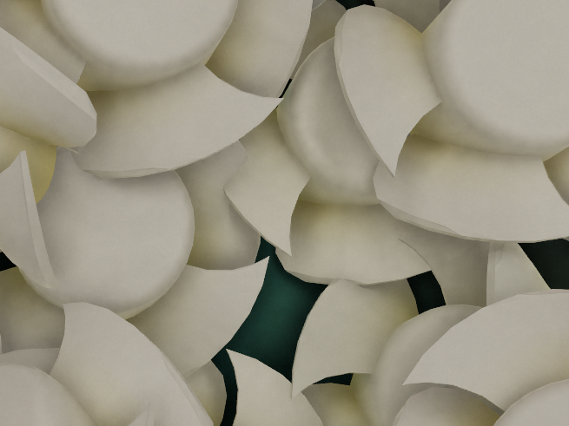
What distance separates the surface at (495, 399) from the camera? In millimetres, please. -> 164
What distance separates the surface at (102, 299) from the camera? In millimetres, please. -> 194
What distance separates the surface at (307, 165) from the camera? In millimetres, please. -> 204
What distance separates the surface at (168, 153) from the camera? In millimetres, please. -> 190
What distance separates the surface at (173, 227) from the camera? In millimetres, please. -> 197
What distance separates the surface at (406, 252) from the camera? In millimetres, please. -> 208
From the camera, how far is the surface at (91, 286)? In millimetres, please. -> 194
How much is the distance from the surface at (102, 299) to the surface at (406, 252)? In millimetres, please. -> 44
